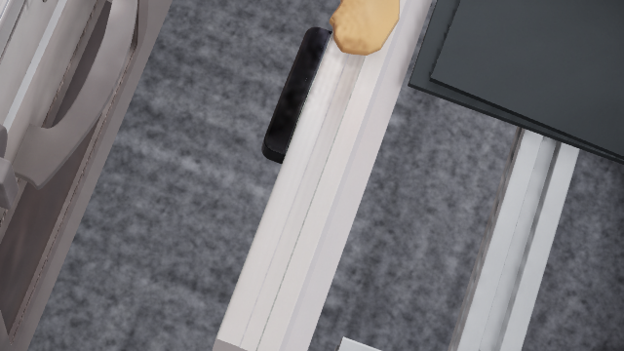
Figure out the depth difference between the surface at (121, 196) and the closer surface at (433, 68)
Give it in centimetres. Roughly is fine. Answer in a sentence. That's about 65cm.
Distance from camera to the surface at (171, 116) minus distance to the surface at (453, 17): what is it, in centimetres? Roughly is fine. Answer in a sentence. The surface at (171, 116) is 67cm farther back.
Say the depth of the surface at (428, 125). Give it in centimetres. Roughly is fine. Tell me briefly. Roughly 120cm from the viewpoint.
What distance is the surface at (245, 34) from the camera at, in centimetres? Roughly is fine. Tell me briefly. 120cm, roughly.
Please report the distance between the lens and the surface at (122, 343). Give it in centimetres. Roughly is fine. Tell me briefly. Roughly 111cm from the viewpoint.
how far away is the surface at (245, 34) from the surface at (122, 343)
Give it in centimetres. Roughly is fine. Tell me briefly. About 27cm, straight-line.
